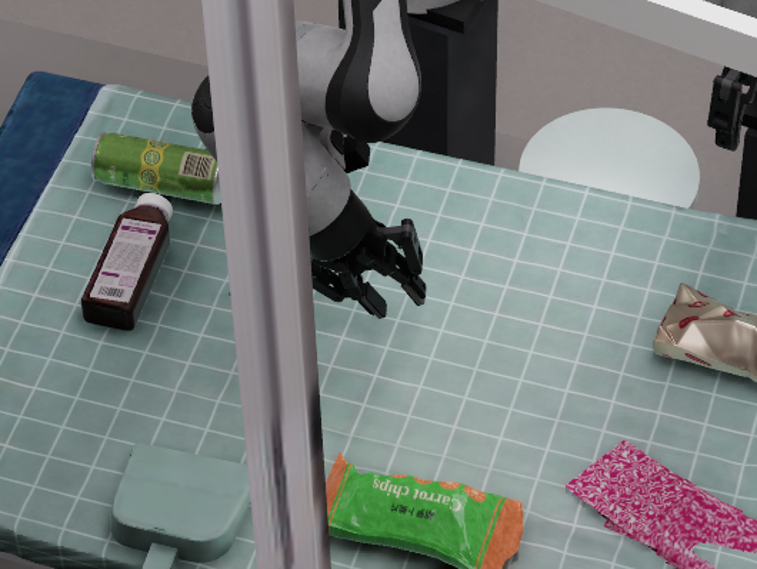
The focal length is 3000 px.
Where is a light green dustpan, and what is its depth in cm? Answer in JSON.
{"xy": [156, 486], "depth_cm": 296.6}
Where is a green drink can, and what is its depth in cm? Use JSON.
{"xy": [170, 167], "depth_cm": 321.6}
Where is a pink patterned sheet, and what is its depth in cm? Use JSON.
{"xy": [669, 536], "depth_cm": 291.7}
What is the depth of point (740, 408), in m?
3.032
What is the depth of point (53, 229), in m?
3.230
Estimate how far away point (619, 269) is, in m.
3.164
